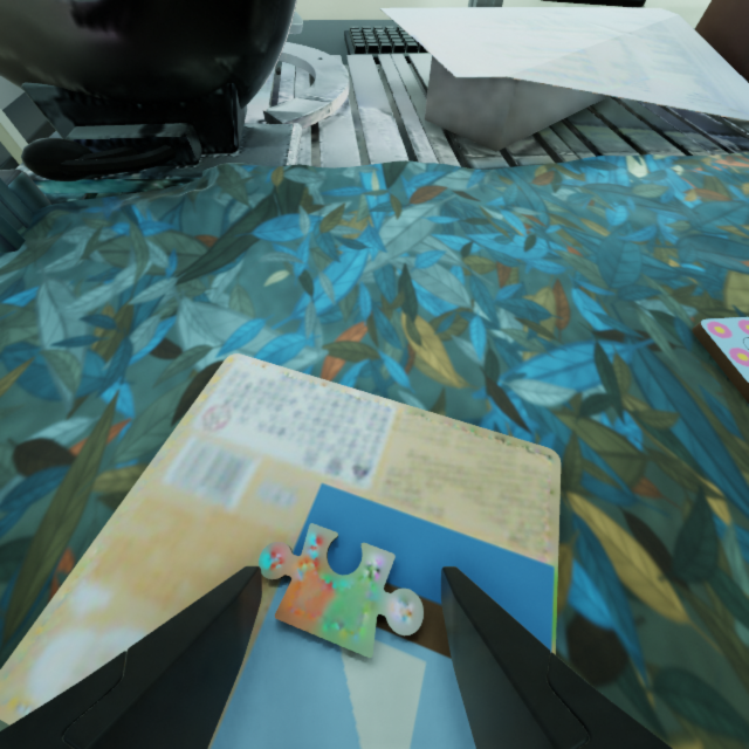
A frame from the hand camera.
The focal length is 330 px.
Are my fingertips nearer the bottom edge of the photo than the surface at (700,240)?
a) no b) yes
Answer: b) yes
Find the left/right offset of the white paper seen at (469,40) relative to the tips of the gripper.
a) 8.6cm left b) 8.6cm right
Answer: b) 8.6cm right
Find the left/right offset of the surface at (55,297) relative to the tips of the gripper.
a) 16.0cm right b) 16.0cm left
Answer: b) 16.0cm left
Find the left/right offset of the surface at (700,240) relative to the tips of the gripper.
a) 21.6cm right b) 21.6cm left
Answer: a) 21.6cm right
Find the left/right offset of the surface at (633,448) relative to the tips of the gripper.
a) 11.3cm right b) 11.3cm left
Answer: a) 11.3cm right
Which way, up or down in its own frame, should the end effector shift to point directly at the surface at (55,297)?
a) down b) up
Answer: b) up
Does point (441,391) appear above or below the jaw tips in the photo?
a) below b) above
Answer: b) above
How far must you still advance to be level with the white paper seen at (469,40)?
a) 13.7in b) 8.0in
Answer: b) 8.0in
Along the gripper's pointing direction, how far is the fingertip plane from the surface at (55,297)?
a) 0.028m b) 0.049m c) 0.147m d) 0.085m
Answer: d) 0.085m
